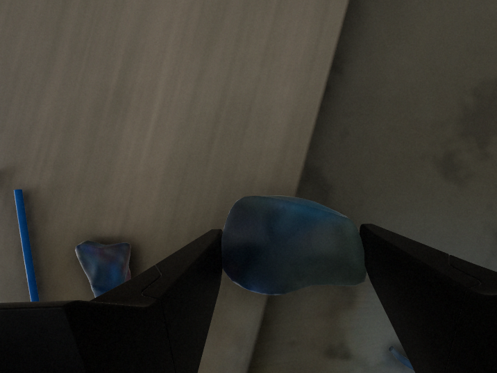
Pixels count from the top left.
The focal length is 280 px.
Q1. The gripper should point straight at the long blue wire. How far must it move in each in-plane direction?
Options: right: 0.137 meters; up: 0.028 meters | left: 0.137 meters; down: 0.028 meters | left: 0.137 meters; up: 0.028 meters | right: 0.137 meters; down: 0.028 meters
A1. left: 0.137 meters; down: 0.028 meters

Q2. What advance is still needed to bring the fingertips level with the long blue wire?
Options: 0.052 meters | 0.035 meters | 0.023 meters | 0.015 meters
A2. 0.035 meters

